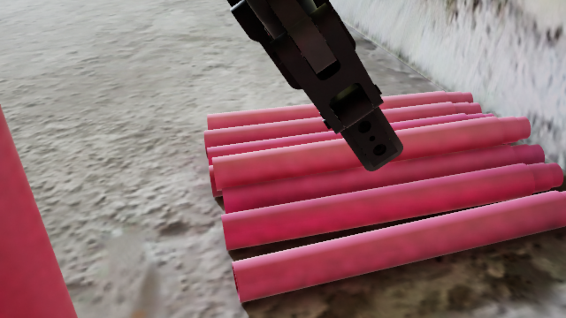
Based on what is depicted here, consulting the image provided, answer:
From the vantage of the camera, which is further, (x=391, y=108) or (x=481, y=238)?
(x=391, y=108)

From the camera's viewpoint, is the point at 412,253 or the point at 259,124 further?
the point at 259,124

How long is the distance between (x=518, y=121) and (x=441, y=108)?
7.6 cm

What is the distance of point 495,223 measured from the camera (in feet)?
1.163

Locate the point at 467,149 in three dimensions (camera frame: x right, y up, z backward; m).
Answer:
(0.141, 0.007, -0.429)

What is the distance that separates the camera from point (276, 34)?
8.92 inches

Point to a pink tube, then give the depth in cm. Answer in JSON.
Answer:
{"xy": [546, 211], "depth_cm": 36.1}

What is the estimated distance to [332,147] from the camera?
0.414m

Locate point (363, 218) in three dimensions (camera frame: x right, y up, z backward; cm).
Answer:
(5.5, -4.1, -38.1)

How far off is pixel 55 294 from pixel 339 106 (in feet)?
0.590

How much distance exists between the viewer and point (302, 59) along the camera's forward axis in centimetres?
20.0

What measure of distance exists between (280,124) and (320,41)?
11.39 inches

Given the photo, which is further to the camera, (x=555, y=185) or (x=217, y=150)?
(x=217, y=150)

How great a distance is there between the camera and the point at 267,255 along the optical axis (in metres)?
0.338

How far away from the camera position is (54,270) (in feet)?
0.219

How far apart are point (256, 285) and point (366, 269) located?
0.069 meters

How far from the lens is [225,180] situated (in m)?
0.404

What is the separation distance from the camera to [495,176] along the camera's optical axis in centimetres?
39.5
